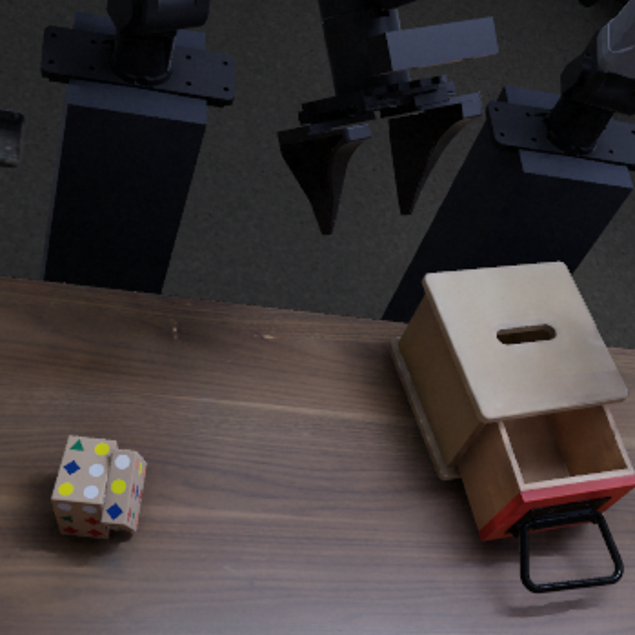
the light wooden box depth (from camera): 0.999 m
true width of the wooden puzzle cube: 0.070 m
